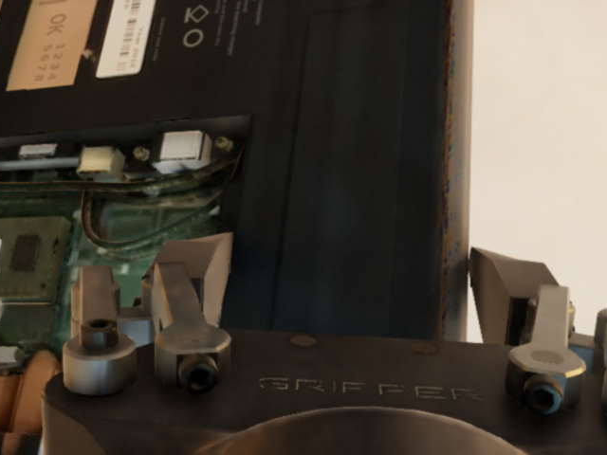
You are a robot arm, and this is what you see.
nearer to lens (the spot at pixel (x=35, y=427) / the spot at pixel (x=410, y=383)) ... The spot at pixel (x=410, y=383).
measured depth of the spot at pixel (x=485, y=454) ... 8.9 cm.
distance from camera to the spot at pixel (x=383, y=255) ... 21.6 cm.
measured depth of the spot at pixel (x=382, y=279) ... 21.4 cm.
